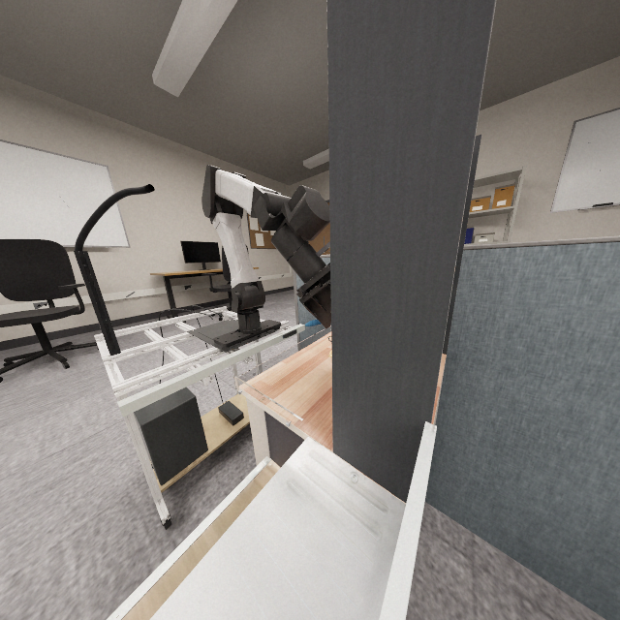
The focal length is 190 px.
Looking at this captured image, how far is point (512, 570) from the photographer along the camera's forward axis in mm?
496

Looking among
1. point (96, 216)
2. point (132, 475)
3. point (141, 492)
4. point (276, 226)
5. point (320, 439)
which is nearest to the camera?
point (320, 439)

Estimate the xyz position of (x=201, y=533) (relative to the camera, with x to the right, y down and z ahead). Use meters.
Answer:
(-0.142, 0.290, 0.242)

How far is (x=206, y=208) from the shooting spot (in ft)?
1.638

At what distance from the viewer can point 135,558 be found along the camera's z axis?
54.4cm

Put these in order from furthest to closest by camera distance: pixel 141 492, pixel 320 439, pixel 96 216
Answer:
pixel 141 492, pixel 96 216, pixel 320 439

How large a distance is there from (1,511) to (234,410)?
808mm

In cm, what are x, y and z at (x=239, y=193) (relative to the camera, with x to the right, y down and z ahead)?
(-15.4, -25.6, 40.9)

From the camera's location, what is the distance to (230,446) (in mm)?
867

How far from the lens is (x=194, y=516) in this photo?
0.629 m

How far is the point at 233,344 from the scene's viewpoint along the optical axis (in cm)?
49.7

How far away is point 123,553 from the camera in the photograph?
1.820ft

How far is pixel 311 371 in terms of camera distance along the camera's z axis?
1.242ft

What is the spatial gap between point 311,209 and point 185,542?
472mm

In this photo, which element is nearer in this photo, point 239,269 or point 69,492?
point 239,269

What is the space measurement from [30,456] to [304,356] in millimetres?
1457

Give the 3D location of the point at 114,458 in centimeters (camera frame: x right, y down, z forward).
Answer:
(-87.2, 66.4, 83.3)

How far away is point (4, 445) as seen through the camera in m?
0.923

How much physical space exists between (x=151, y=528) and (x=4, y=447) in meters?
1.029

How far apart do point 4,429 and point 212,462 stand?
126.5 cm

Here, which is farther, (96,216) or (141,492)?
(141,492)

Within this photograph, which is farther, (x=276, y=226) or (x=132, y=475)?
(x=132, y=475)

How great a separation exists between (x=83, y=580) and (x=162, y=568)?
2.273ft
